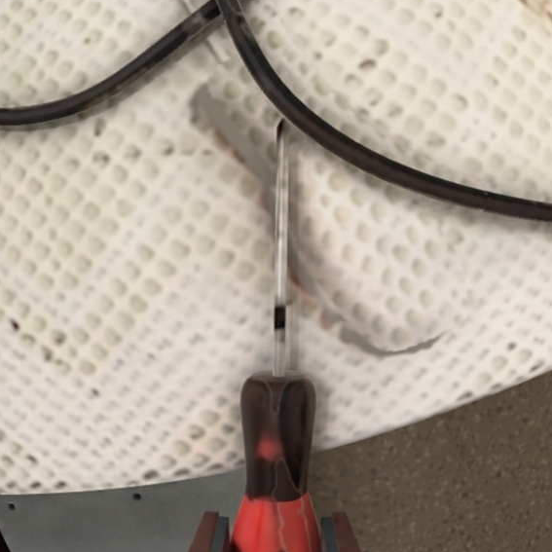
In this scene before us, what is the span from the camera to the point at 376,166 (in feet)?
0.39

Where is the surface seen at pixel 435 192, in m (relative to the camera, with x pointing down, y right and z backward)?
(-0.020, 0.040, -0.121)

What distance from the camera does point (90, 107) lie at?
132mm

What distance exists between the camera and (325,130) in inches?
4.62

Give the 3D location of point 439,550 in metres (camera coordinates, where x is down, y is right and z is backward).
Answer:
(0.622, 0.353, -0.986)

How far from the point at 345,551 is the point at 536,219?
0.331 ft

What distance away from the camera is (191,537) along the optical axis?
1.885 feet

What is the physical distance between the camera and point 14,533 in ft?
1.90

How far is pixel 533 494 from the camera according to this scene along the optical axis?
3.193 feet

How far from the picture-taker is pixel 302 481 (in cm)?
12.7

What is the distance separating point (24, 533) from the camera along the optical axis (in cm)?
58.0

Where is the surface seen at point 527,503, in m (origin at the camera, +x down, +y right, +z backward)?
(0.531, 0.550, -0.976)

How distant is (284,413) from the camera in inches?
4.79

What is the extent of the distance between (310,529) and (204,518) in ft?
0.10

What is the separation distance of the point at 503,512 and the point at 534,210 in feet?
3.63

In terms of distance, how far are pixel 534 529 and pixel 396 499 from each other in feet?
1.21
